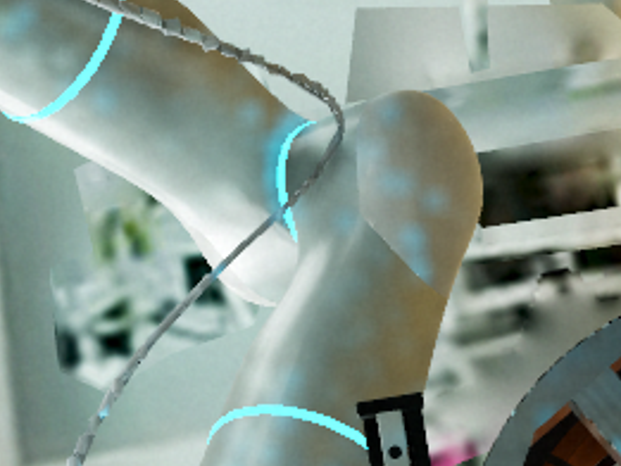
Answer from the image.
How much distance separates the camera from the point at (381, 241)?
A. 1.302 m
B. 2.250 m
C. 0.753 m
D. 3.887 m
C
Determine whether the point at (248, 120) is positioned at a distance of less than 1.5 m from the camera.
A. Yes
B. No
A
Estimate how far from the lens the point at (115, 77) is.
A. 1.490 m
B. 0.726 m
B
